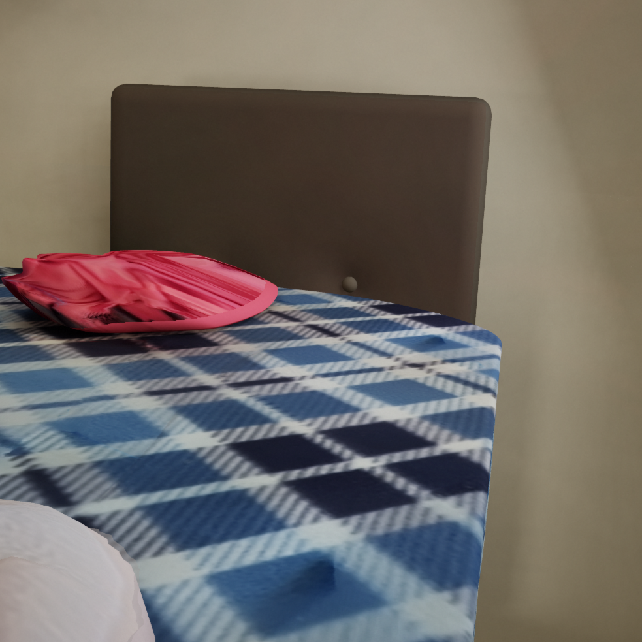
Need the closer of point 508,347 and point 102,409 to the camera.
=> point 102,409
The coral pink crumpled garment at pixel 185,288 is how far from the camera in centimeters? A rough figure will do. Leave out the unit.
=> 75
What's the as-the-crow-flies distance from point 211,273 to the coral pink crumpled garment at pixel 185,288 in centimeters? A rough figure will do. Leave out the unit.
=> 7
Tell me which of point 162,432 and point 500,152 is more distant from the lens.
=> point 500,152
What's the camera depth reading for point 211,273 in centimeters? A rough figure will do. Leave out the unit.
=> 82
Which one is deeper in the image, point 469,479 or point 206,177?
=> point 206,177
